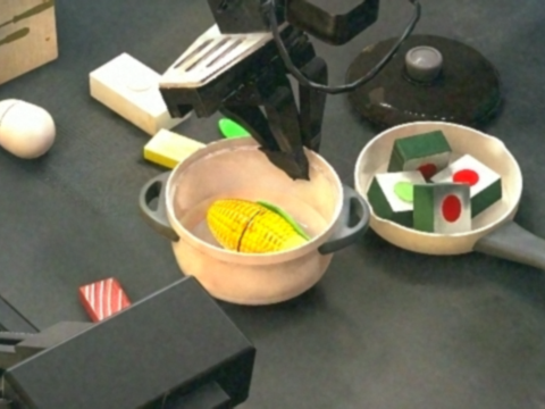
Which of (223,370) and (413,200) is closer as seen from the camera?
(223,370)

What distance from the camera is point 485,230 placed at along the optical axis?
1544 mm

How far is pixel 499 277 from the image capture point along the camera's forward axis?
61.06 inches

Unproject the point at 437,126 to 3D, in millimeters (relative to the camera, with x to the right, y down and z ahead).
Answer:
(117, -55, 1620)

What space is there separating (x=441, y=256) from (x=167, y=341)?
0.628 m

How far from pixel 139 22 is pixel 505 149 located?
0.327 m

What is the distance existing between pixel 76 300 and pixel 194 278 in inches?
22.04

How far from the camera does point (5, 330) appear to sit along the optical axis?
1515 millimetres

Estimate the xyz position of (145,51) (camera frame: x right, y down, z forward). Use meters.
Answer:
(-0.096, -0.116, 1.734)

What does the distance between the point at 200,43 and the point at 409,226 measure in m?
0.207

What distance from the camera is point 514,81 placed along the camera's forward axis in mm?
1709

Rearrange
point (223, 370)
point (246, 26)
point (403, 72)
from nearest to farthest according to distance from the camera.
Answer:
point (223, 370), point (246, 26), point (403, 72)

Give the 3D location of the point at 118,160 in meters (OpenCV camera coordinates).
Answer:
(-0.110, -0.031, 1.640)

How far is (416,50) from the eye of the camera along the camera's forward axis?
66.23 inches

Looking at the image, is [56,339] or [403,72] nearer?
[56,339]

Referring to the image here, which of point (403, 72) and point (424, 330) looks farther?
point (403, 72)

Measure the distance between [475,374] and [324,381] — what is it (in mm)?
98

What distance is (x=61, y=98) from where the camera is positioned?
1.692m

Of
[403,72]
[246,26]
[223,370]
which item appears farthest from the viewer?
[403,72]

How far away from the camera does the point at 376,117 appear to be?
5.445ft

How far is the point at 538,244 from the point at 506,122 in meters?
0.171

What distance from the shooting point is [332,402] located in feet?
4.804

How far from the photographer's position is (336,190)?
4.926 feet
